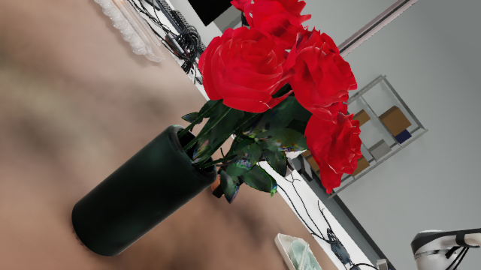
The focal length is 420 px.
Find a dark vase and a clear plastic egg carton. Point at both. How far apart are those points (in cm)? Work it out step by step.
Dark vase: at (155, 173), depth ~ 52.2 cm
Clear plastic egg carton: at (123, 16), depth ~ 115.0 cm
Gap in the image plane ~ 42.6 cm
Depth gap = 115.0 - 52.2 = 62.8 cm
Distance = sqrt(gap in the image plane**2 + depth gap**2) = sqrt(42.6**2 + 62.8**2) = 75.9 cm
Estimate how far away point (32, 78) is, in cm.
71.2
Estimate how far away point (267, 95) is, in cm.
40.4
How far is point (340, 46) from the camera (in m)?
1.37
